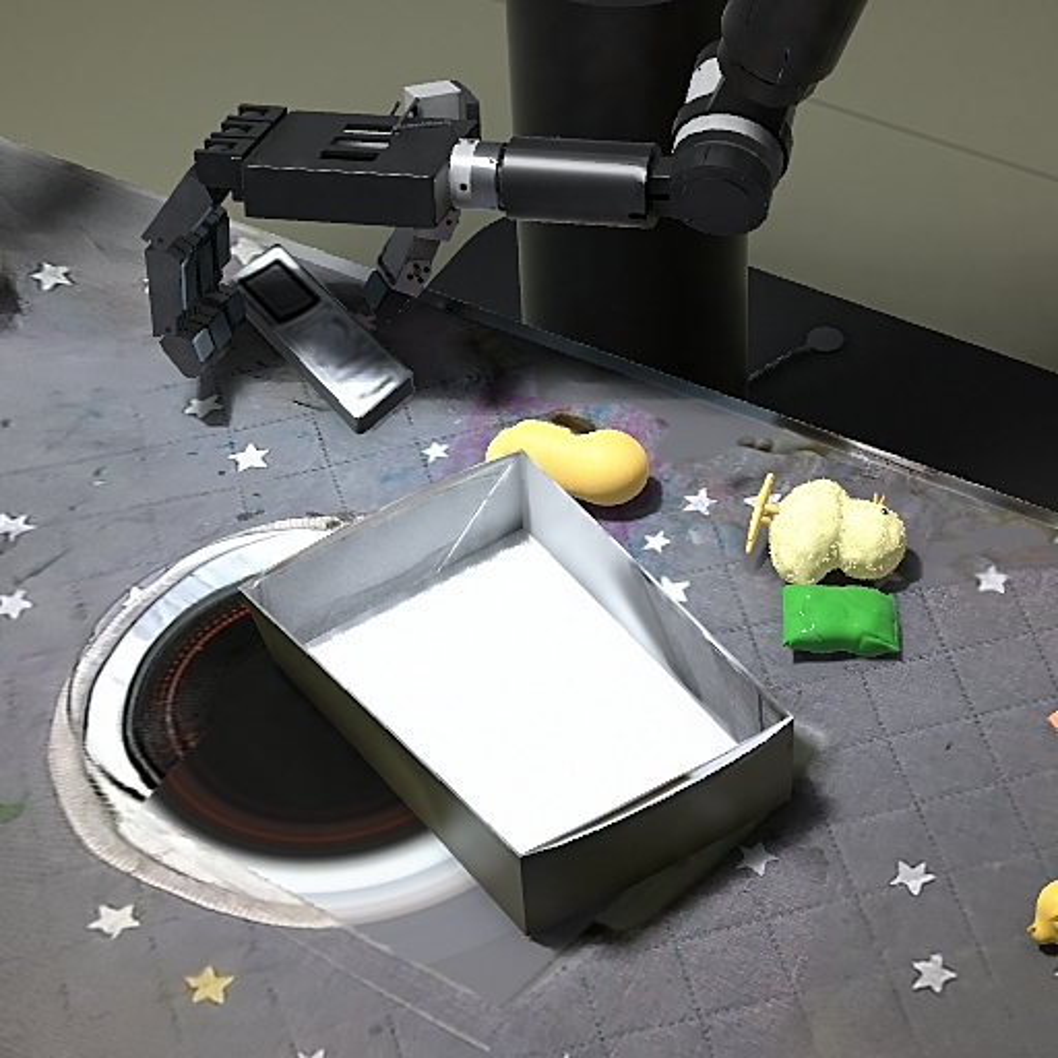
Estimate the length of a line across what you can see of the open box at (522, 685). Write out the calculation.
Physical size: about 19.7 cm
Opposite edges: (400, 797), (646, 572)
Size in the image = sqrt((646 - 400)^2 + (797 - 572)^2) = 333 px
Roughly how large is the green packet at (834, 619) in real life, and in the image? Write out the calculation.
Physical size: about 6.6 cm
Opposite edges: (783, 617), (896, 622)
Size in the image = sqrt((896 - 783)^2 + (622 - 617)^2) = 113 px
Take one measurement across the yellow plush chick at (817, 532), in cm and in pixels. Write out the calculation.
Physical size: about 9.2 cm
Opposite edges: (750, 525), (904, 542)
Size in the image = sqrt((904 - 750)^2 + (542 - 525)^2) = 155 px
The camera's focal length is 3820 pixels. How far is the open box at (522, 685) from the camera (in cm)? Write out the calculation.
Distance from the camera = focal length * physical size / size in the image = 3820 * 19.7 / 333 = 226.0 cm
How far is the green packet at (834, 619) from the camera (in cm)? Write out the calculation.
Distance from the camera = focal length * physical size / size in the image = 3820 * 6.6 / 113 = 223.1 cm
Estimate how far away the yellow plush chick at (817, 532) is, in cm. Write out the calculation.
Distance from the camera = focal length * physical size / size in the image = 3820 * 9.2 / 155 = 226.7 cm
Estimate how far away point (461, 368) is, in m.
2.428
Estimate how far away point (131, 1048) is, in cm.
205.2
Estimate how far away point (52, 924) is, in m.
2.115
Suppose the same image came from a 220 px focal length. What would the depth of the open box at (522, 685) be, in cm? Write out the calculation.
Distance from the camera = focal length * physical size / size in the image = 220 * 19.7 / 333 = 13.0 cm
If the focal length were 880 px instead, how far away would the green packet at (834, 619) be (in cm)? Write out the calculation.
Distance from the camera = focal length * physical size / size in the image = 880 * 6.6 / 113 = 51.4 cm
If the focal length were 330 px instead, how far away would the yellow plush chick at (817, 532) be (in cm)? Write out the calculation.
Distance from the camera = focal length * physical size / size in the image = 330 * 9.2 / 155 = 19.6 cm
